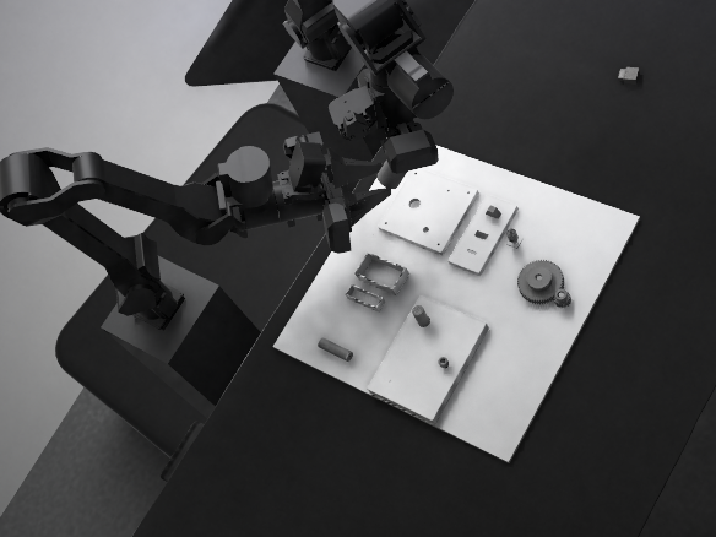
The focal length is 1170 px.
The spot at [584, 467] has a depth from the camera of 1.47 meters.
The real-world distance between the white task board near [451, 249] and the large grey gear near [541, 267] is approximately 0.14 meters.
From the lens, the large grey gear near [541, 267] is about 1.58 meters away.
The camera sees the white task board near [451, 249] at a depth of 1.65 meters.
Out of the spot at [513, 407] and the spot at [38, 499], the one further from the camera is the spot at [38, 499].
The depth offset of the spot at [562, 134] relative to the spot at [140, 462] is -0.86 meters.
